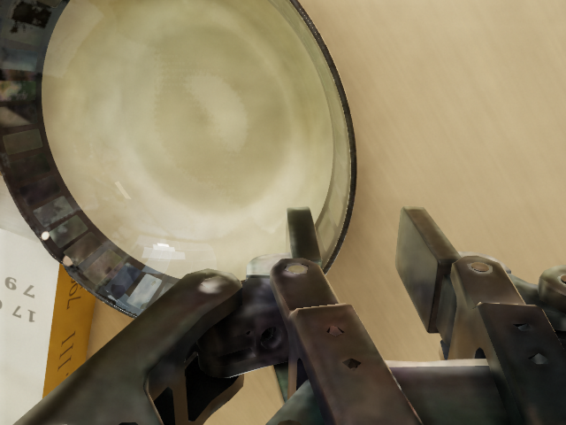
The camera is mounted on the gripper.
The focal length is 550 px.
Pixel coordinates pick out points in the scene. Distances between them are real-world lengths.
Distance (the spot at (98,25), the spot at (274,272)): 8.6 inches
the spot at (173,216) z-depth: 12.8 inches
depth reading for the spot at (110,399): 3.4 inches
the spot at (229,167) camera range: 12.1 inches
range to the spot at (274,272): 4.9 inches
